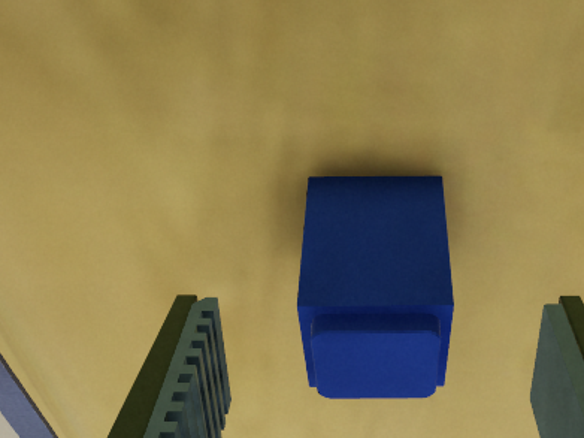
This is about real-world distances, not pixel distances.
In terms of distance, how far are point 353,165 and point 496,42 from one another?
4.4cm

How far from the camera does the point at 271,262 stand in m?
0.20

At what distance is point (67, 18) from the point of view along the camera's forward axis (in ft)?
0.48

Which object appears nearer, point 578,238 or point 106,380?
point 578,238

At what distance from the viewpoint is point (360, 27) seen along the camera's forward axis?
5.60 inches

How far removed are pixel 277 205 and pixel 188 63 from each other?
0.04m

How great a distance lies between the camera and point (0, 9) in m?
0.15

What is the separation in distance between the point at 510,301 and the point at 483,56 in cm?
8.4

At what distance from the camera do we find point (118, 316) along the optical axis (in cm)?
22.0

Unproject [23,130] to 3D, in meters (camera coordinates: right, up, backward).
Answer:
(-0.060, 0.020, -0.170)

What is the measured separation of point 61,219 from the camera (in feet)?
0.62

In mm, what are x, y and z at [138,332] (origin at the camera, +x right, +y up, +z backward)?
(-47, -35, -226)

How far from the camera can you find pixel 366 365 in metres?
0.15

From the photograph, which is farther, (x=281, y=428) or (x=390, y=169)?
(x=281, y=428)

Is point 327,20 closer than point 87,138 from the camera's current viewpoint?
Yes

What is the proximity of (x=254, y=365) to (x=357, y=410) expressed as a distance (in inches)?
1.75

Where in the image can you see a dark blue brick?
[395, 301]

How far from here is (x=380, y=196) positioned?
165 mm
